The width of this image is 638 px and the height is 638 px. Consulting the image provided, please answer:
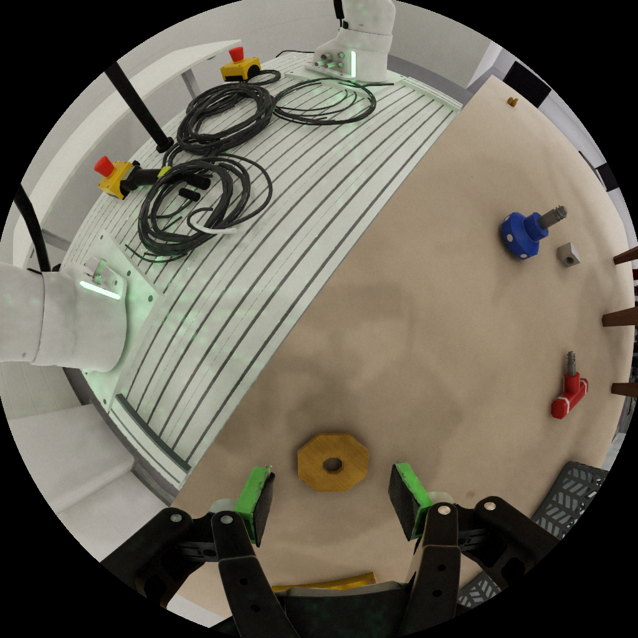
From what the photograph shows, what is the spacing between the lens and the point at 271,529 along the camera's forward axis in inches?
4.35

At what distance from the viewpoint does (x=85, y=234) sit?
0.30 metres

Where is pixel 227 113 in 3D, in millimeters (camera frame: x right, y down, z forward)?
(-204, -459, 327)

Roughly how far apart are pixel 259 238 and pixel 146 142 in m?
0.49

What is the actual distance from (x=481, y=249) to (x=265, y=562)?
1.003 ft

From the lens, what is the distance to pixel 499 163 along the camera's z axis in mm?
145

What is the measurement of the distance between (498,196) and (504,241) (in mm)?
50

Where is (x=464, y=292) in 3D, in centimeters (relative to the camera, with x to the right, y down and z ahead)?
(9.7, -1.8, 12.9)

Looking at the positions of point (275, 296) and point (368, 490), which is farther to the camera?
point (275, 296)

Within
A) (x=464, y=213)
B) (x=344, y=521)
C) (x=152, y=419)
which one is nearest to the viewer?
(x=344, y=521)

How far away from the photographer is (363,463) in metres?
0.11

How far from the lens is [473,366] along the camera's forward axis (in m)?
0.12

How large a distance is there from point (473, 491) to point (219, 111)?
0.72 meters

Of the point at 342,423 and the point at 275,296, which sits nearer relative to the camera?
the point at 342,423

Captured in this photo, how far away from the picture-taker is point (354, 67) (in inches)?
11.17

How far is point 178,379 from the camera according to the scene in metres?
0.27

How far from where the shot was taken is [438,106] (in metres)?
0.34

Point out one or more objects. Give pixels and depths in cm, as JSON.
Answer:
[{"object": "nut", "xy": [566, 255], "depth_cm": 12.0}, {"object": "red knob", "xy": [559, 408], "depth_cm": 10.7}, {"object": "blue knob", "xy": [534, 228], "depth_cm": 10.0}, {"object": "octagonal wooden disc", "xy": [308, 454], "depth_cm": 11.4}]
